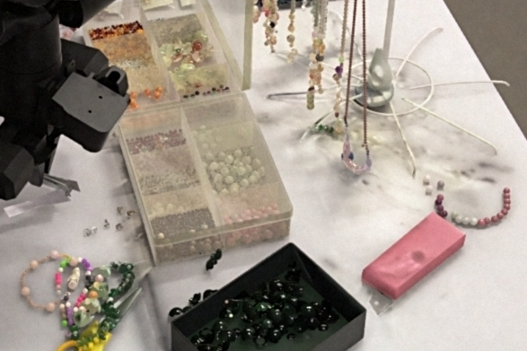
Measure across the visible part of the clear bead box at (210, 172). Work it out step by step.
Actual size ≈ 13.8 cm
Edge pixels: (133, 190), (272, 159)
Apparent size = √((272 - 133)² + (190 - 159)²) = 142 px
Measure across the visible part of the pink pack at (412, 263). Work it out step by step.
Actual size ≈ 4.2 cm
Edge pixels: (395, 242), (423, 277)
Apparent size = √((423 - 395)² + (277 - 242)²) = 45 px
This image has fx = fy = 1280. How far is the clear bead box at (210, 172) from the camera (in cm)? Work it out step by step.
Distance = focal length × actual size / apparent size = 1280 × 13.8 / 142 = 124.4 cm
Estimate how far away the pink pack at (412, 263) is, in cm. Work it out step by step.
Distance = focal length × actual size / apparent size = 1280 × 4.2 / 45 = 119.5 cm
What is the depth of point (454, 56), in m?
1.432
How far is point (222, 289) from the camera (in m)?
1.132
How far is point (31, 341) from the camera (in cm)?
112.9
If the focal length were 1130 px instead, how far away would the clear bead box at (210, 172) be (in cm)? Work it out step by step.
Distance = focal length × actual size / apparent size = 1130 × 13.8 / 142 = 109.8 cm
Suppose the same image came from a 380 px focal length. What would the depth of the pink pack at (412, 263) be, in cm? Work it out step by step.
Distance = focal length × actual size / apparent size = 380 × 4.2 / 45 = 35.5 cm
